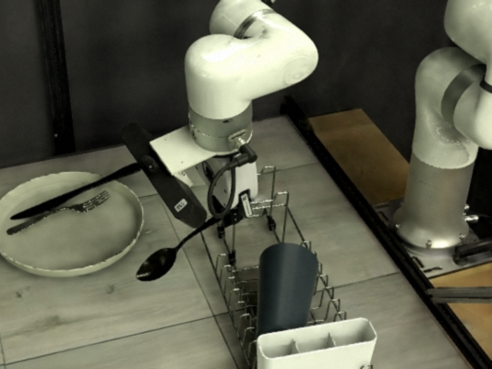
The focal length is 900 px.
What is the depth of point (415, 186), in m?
1.40
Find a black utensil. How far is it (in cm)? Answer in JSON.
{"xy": [130, 170], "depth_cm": 157.0}
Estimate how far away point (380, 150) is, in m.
1.68
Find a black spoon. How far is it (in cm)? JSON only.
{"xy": [164, 254], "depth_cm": 128.0}
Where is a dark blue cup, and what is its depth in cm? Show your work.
Pixel: (283, 286)
Opposite edges: (257, 290), (313, 292)
Size in the image = sqrt((313 - 257)^2 + (292 - 290)^2) = 56 px
Real size ≈ 7.9 cm
Distance from the camera = focal length * real size / size in the image = 900 * 7.9 / 56 = 127.0 cm
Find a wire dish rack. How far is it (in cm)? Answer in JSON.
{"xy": [221, 227], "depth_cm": 146.8}
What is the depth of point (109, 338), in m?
1.30
